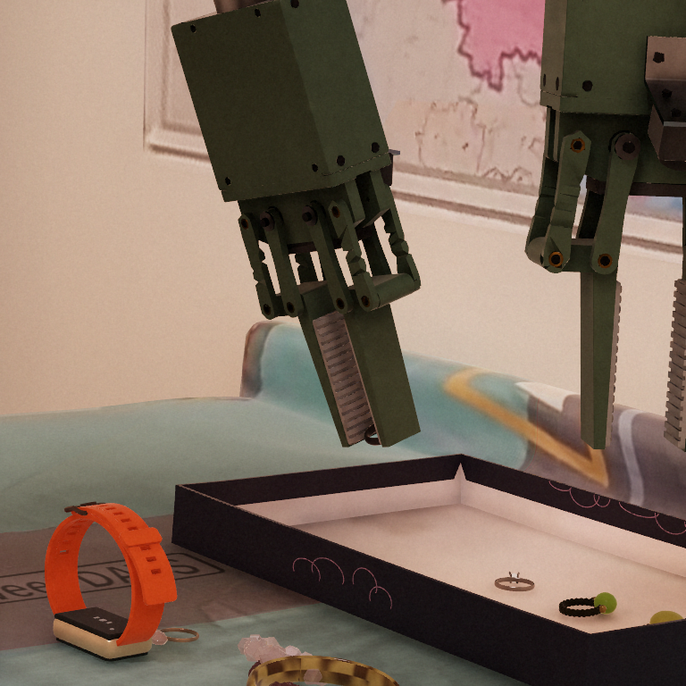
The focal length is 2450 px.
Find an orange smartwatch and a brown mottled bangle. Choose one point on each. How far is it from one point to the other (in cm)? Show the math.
Orange smartwatch: at (124, 522), depth ≈ 104.0 cm
Brown mottled bangle: at (281, 669), depth ≈ 100.1 cm
Gap in the image plane ≈ 8.8 cm
Depth gap = 104.0 − 100.1 = 3.9 cm
Straight-line distance = √(gap in the image plane² + depth gap²) = √(8.8² + 3.9²) = 9.6 cm
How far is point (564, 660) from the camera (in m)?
1.017
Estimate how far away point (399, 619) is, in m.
1.101
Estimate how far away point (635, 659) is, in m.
1.023
